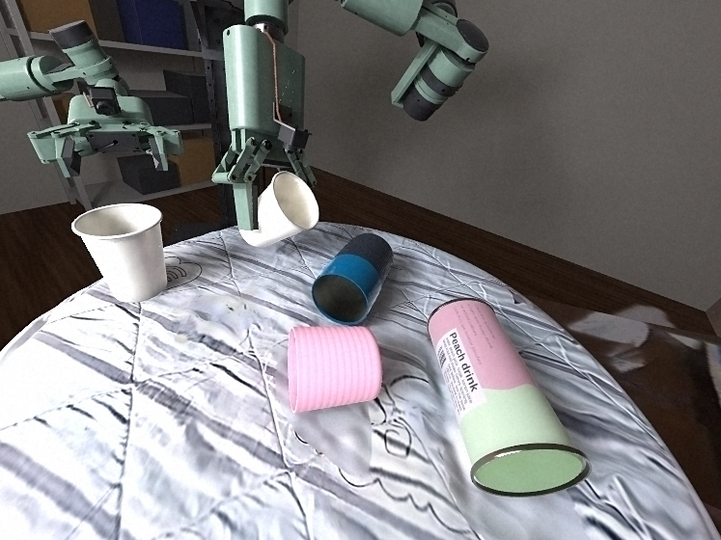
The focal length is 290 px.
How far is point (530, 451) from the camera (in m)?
0.164
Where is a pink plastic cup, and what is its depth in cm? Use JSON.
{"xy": [313, 367], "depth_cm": 19.9}
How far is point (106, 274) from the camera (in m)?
0.278
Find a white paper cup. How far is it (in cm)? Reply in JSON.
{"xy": [285, 207], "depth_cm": 37.8}
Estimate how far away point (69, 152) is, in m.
0.309
